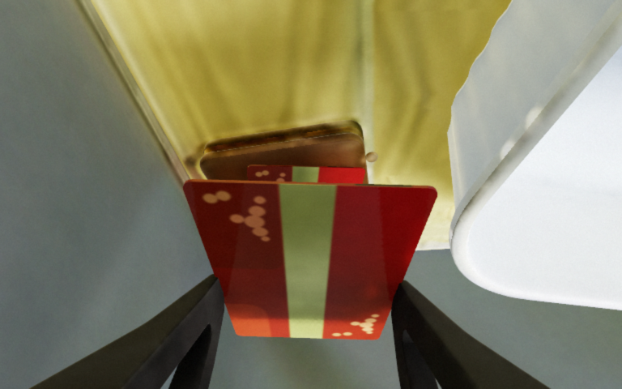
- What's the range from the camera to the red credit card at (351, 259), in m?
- 0.099 metres
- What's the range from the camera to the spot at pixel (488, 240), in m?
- 0.159 metres
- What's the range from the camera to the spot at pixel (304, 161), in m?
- 0.169 metres
